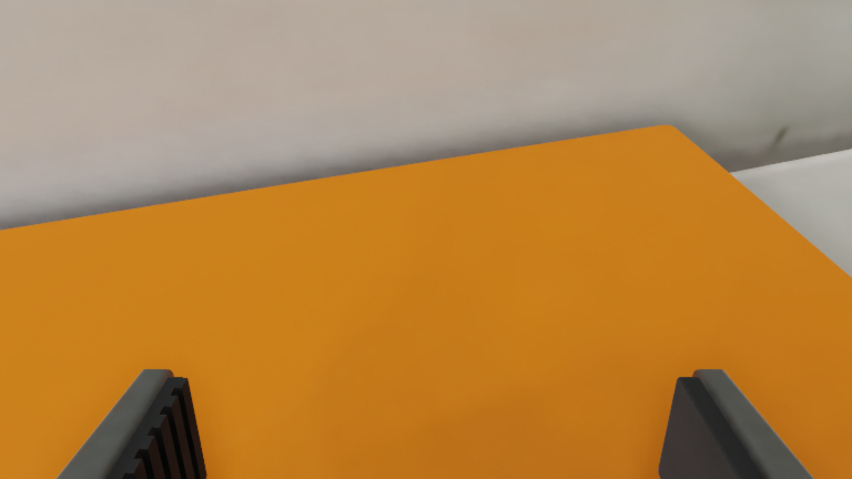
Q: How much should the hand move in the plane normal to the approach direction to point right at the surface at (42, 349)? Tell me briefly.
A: Shift 9.0 centimeters left and 1.4 centimeters down.
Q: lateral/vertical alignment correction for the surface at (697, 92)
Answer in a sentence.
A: For the TCP to aim directly at the surface at (697, 92), the required in-plane correction is 10.2 centimeters right and 2.1 centimeters up.
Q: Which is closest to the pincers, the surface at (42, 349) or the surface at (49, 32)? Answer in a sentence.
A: In the comparison of the surface at (42, 349) and the surface at (49, 32), the gripper's nearest is the surface at (42, 349).
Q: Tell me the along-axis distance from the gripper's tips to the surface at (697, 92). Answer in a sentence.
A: Along where the gripper points, the separation between its tips and the surface at (697, 92) is 14.7 centimeters.
